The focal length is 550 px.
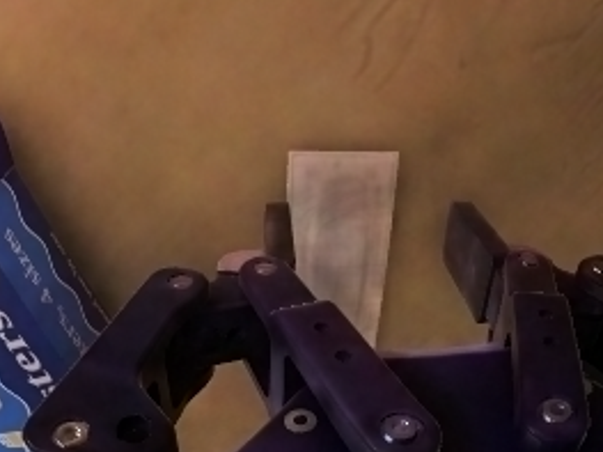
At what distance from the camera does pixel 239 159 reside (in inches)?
6.72

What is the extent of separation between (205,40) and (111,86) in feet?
0.11

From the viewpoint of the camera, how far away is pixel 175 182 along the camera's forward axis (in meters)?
0.17

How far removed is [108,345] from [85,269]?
99 mm

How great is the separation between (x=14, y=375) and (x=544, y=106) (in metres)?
0.20

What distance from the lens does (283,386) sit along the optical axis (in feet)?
0.34

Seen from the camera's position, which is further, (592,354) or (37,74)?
(37,74)

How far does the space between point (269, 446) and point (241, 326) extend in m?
0.05

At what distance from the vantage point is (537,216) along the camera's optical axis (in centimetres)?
19.1

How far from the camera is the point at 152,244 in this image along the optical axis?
0.597 feet

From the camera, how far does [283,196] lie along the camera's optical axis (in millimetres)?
178

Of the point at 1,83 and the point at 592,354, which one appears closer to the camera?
the point at 592,354

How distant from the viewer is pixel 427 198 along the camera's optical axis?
0.18m

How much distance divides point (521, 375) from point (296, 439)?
0.04 meters

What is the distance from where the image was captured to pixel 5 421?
0.16m

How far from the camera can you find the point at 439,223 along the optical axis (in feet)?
0.62

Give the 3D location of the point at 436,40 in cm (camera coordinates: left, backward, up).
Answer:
(-4.2, -15.8, 5.6)

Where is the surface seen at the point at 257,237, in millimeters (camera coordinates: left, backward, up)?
(15, -184, -4)

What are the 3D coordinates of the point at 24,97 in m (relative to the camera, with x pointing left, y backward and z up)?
(0.088, -0.155, 0.039)

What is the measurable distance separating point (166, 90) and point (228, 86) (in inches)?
0.75

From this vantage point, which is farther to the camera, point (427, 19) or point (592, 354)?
point (427, 19)
